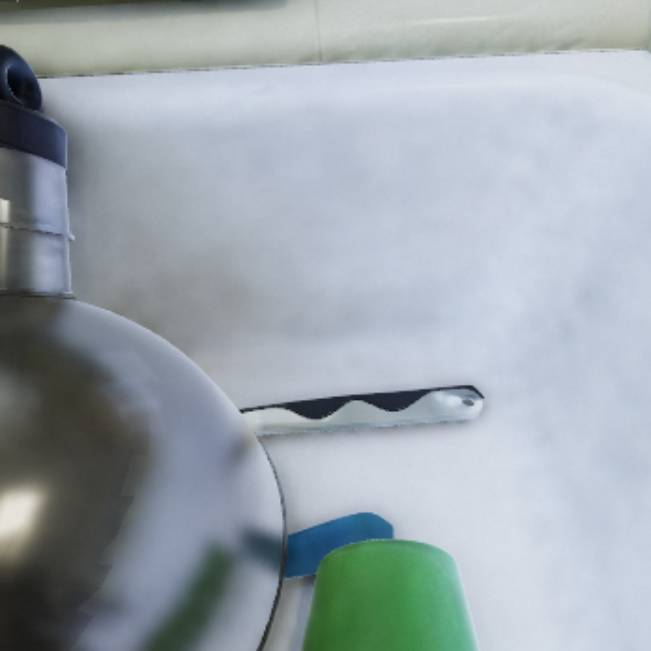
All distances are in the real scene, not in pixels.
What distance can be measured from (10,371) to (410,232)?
6.63 inches

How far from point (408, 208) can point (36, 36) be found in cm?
15.9

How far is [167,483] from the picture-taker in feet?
0.449

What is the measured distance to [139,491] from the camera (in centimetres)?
13.0

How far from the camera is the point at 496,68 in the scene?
197 millimetres

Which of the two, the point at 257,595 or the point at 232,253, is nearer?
the point at 257,595

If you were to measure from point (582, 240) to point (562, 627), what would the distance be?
16.9cm

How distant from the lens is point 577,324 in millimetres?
208

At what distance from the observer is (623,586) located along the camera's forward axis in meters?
0.167

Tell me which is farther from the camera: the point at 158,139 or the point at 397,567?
the point at 158,139

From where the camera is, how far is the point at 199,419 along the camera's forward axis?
160 millimetres

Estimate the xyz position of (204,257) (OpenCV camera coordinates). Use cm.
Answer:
(-5.5, -3.0, 23.9)

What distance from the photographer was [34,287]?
0.177 meters

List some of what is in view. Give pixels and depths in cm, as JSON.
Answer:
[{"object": "steel kettle", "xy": [36, 580], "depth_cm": 11.1}, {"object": "utensil", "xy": [375, 414], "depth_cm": 25.8}]

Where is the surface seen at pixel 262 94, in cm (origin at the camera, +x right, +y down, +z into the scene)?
(-2.2, -8.6, 19.7)

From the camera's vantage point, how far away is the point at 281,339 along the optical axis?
0.276 meters

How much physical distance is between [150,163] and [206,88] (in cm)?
3.7

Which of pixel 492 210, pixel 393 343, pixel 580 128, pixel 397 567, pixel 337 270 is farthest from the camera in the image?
pixel 393 343
